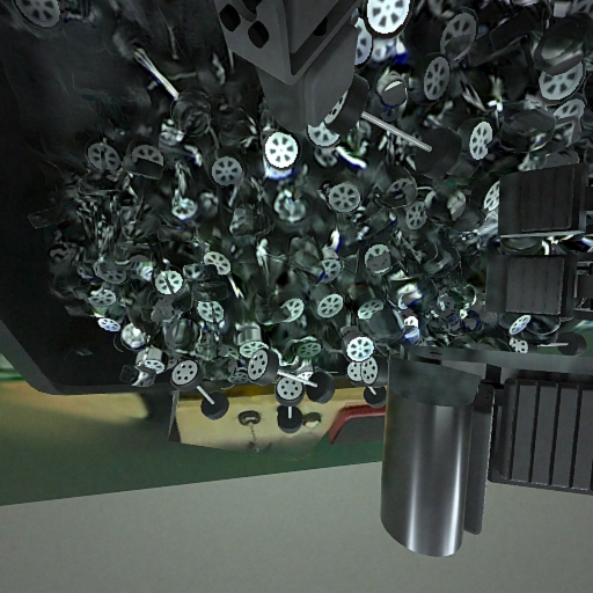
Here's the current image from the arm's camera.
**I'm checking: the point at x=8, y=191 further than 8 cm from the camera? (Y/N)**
Y

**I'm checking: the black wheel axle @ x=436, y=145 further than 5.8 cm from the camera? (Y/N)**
Y

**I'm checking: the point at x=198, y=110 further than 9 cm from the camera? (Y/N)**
Y

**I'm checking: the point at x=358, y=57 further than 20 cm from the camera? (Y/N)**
N

